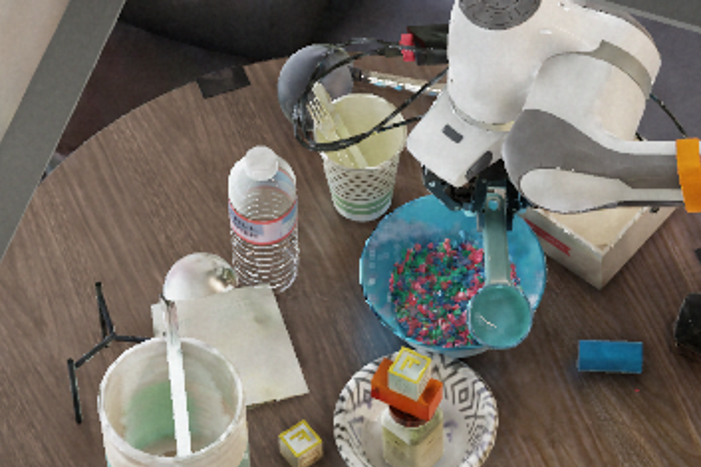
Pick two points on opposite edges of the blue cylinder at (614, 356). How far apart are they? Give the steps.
Physical size ≈ 6.1 cm
Opposite edges: (578, 355), (643, 357)
Size in the image = √((643 - 578)² + (357 - 355)²) = 65 px
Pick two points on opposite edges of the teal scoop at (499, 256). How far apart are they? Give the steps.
Physical size ≈ 14.2 cm
Opposite edges: (499, 194), (499, 349)
Size in the image = 349 - 194 = 155 px
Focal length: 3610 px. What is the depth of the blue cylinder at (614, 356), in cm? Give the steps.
Distance = focal length · physical size / size in the image = 3610 · 6.1 / 65 = 338.8 cm
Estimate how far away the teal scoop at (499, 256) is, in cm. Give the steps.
Distance = focal length · physical size / size in the image = 3610 · 14.2 / 155 = 330.7 cm
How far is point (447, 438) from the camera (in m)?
3.38
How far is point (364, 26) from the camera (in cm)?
441.9
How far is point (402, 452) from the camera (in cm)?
331.5
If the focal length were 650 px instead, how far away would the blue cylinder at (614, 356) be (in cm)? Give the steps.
Distance = focal length · physical size / size in the image = 650 · 6.1 / 65 = 61.0 cm
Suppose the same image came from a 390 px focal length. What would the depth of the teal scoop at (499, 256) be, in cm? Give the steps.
Distance = focal length · physical size / size in the image = 390 · 14.2 / 155 = 35.7 cm
